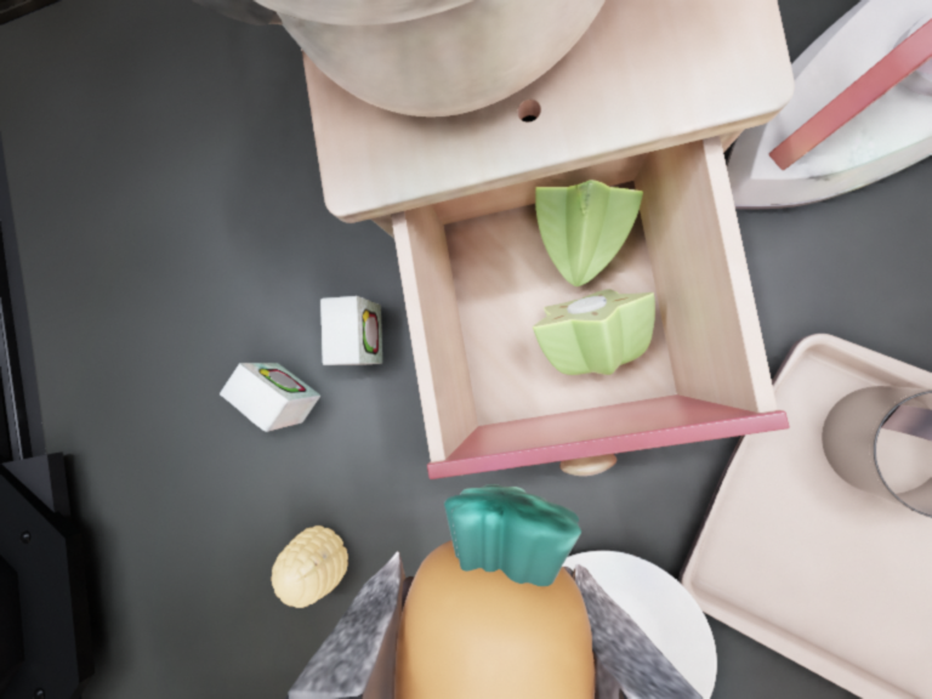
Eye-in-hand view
Relative to my fingers, the grey cylinder @ (859, 437) is on my right.
In the pointing direction, the distance still to close between the jaws and the white box @ (277, 392) is 0.14 meters.
The end effector points straight at the green toy @ (609, 337) after shifting 0.05 meters right and 0.03 meters up.
The forward offset of the green toy @ (609, 337) from the gripper's fingertips along the gripper's pointing direction is 0.09 meters.
The fingertips would draw level with the yellow toy food @ (301, 572) after a forward move of 0.10 meters.
